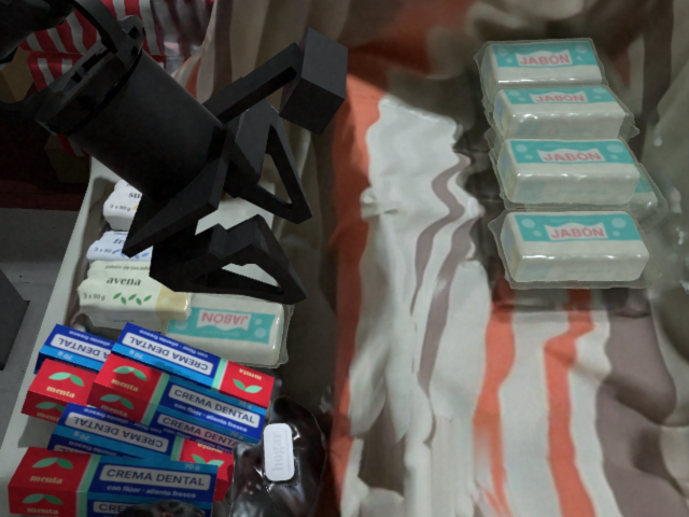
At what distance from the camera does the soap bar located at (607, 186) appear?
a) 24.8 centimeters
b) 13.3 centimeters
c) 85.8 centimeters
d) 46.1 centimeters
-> d)
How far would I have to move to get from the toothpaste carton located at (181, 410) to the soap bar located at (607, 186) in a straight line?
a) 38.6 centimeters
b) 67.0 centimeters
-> a)
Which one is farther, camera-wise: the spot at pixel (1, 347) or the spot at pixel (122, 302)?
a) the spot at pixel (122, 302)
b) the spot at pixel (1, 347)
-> b)
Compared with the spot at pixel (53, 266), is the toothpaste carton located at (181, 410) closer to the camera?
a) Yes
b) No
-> a)
